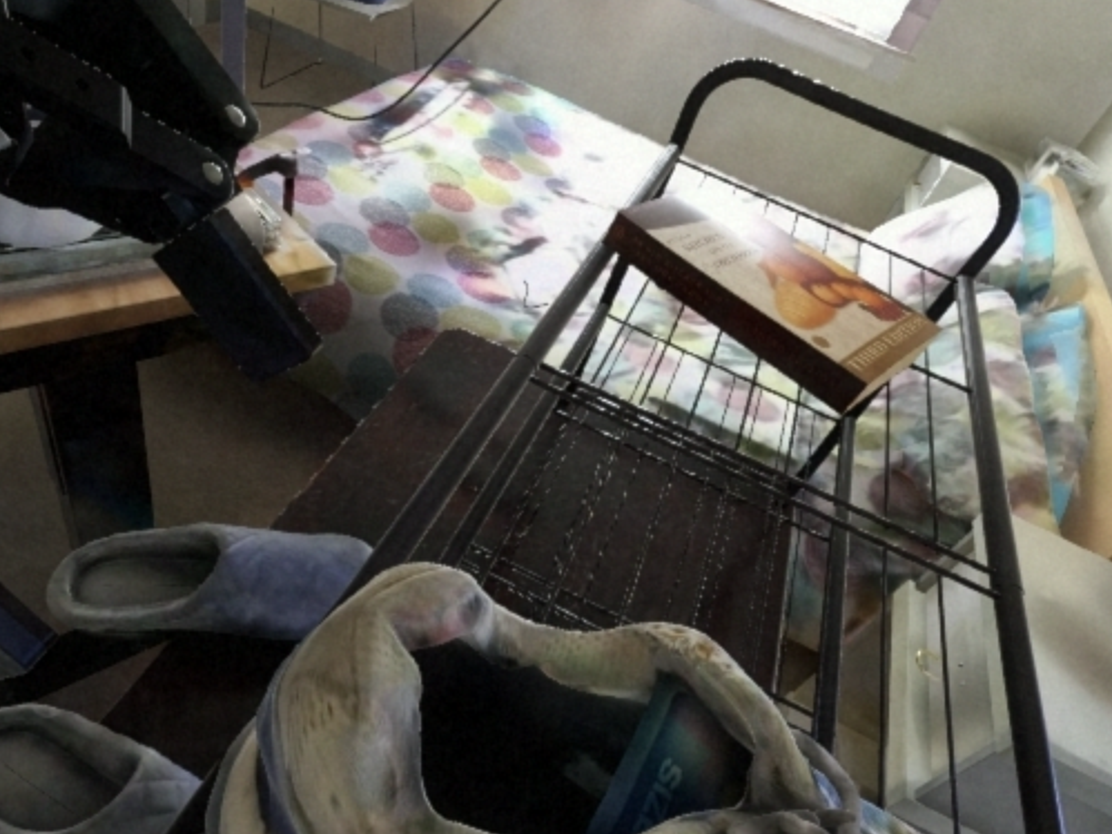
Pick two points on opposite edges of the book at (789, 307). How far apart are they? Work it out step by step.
Physical size ≈ 20.5 cm
Edge pixels: (630, 207), (896, 374)
Size in the image = √((896 − 630)² + (374 − 207)²) = 314 px
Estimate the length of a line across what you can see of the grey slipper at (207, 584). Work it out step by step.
Physical size ≈ 9.1 cm
Edge pixels: (205, 639), (211, 524)
Size in the image = √((211 − 205)² + (639 − 524)²) = 115 px
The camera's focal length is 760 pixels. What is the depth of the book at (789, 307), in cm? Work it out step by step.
Depth = focal length × physical size ÷ size in the image = 760 × 20.5 ÷ 314 = 49.6 cm
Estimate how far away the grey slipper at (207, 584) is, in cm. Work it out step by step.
Depth = focal length × physical size ÷ size in the image = 760 × 9.1 ÷ 115 = 60.1 cm
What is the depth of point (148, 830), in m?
0.429
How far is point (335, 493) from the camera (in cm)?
74.2
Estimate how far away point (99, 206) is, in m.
0.163
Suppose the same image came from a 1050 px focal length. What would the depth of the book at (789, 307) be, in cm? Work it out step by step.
Depth = focal length × physical size ÷ size in the image = 1050 × 20.5 ÷ 314 = 68.6 cm
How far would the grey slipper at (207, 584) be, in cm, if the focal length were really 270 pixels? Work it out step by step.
Depth = focal length × physical size ÷ size in the image = 270 × 9.1 ÷ 115 = 21.4 cm
